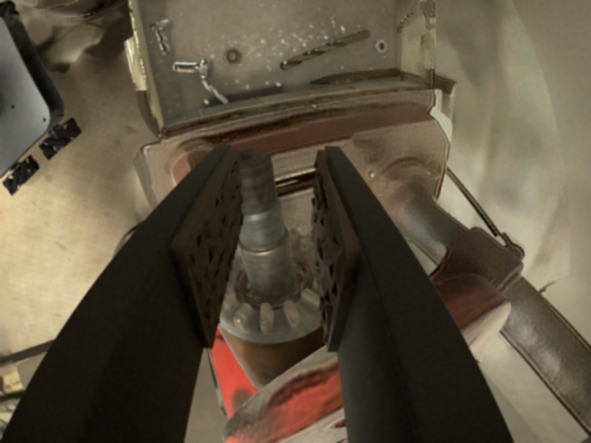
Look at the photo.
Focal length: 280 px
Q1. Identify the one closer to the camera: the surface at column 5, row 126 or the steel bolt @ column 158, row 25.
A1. The steel bolt @ column 158, row 25.

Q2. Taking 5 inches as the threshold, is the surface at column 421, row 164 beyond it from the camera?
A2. Yes.

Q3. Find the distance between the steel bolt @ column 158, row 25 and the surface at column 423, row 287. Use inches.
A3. 10.9 inches.

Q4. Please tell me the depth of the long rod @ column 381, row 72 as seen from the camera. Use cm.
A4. 30.3 centimetres.

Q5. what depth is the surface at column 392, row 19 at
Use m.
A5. 0.280 metres.

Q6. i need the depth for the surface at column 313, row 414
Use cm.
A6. 8.2 centimetres.

